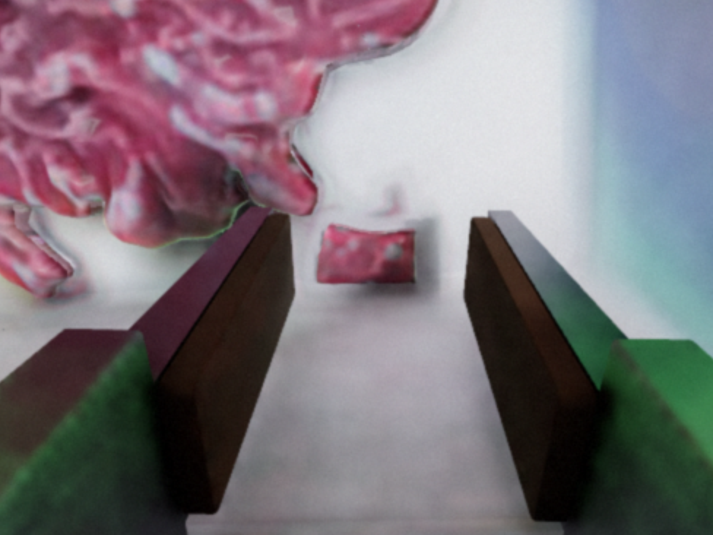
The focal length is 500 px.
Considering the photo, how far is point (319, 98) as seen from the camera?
0.11 meters

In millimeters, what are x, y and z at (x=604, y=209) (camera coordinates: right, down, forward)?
(52, -12, 104)

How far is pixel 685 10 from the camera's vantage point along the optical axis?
0.08 metres

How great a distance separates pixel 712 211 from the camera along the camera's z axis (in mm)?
79

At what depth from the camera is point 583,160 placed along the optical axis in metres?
0.11

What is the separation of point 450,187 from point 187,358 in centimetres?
8.2

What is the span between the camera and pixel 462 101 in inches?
4.30

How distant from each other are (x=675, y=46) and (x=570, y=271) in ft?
0.16

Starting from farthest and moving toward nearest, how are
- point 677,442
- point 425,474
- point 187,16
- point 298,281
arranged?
point 298,281 → point 187,16 → point 425,474 → point 677,442

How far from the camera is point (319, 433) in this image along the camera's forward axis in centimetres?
7.9

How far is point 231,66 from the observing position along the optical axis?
10.0 centimetres

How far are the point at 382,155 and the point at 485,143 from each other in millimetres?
23

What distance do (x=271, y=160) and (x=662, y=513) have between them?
93 mm

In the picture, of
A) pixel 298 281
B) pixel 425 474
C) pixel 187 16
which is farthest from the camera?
pixel 298 281

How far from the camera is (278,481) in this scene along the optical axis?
0.232 feet

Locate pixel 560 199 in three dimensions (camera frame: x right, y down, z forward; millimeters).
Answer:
(46, -15, 112)

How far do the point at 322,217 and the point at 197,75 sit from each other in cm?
3.8

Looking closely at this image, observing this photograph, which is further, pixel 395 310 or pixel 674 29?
pixel 395 310

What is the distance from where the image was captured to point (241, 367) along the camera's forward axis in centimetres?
5.5

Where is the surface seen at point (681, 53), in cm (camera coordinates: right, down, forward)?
(5.4, -3.5, 8.2)

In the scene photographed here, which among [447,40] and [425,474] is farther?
[447,40]

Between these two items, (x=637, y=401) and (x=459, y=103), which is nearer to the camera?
(x=637, y=401)

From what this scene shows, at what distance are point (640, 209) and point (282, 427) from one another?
7.7 cm
